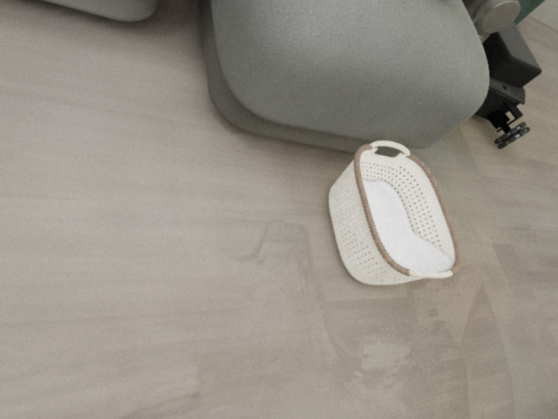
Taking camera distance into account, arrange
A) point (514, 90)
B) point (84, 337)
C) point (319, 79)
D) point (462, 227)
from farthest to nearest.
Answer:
point (514, 90), point (462, 227), point (319, 79), point (84, 337)

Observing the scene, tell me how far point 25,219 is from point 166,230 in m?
0.207

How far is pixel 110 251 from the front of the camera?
24.36 inches

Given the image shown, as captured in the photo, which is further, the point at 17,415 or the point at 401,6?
the point at 401,6

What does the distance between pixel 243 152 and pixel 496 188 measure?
3.062ft

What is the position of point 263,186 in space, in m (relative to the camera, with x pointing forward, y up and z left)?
(0.830, 0.050, 0.032)

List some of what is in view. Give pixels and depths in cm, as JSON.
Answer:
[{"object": "laundry basket", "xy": [384, 253], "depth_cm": 70.8}]

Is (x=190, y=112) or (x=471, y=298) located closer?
(x=190, y=112)

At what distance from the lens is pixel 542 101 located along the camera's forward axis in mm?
1926

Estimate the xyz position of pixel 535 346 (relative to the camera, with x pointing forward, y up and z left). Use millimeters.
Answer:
(1025, -363, -678)

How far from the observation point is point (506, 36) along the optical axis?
4.344 ft

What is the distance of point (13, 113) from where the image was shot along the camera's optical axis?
25.41 inches

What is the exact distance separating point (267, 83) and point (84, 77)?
356 mm

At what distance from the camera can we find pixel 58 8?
0.785m

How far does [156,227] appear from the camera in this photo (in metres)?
0.673

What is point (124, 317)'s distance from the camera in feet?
1.916

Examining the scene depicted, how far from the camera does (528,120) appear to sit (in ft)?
5.647

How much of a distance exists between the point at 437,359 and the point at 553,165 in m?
1.236
